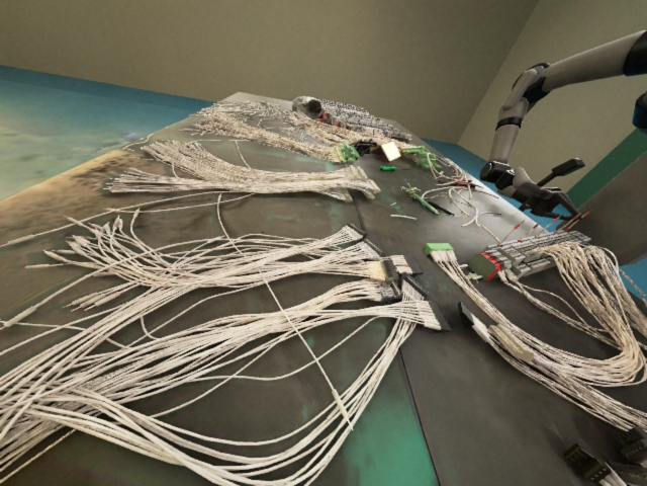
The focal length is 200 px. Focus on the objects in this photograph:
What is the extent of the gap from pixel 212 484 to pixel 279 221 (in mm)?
353

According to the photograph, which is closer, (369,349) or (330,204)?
(369,349)

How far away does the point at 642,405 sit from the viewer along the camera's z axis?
0.258m

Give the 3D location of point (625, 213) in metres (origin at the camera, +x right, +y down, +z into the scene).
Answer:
(0.781, -0.077, 0.515)

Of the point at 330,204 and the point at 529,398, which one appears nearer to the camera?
the point at 529,398

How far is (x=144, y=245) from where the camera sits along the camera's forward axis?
306 mm

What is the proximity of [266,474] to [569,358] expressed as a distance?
41.3 centimetres

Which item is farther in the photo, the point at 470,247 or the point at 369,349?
the point at 470,247

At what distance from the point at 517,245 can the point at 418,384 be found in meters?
0.367

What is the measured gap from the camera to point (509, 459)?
0.197 meters

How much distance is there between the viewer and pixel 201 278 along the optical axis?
0.272 metres

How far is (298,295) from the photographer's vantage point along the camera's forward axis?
297 millimetres

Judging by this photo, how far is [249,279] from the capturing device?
288 millimetres

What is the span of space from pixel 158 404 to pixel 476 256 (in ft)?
1.678

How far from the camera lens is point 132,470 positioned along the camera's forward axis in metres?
0.157

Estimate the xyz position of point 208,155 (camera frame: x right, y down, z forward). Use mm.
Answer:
(-329, -251, 571)

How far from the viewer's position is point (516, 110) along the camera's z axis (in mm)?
636

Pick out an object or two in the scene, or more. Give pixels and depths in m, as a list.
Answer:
- white harnesses (194, 166): 0.513 m
- white wire harness (168, 455): 0.156 m
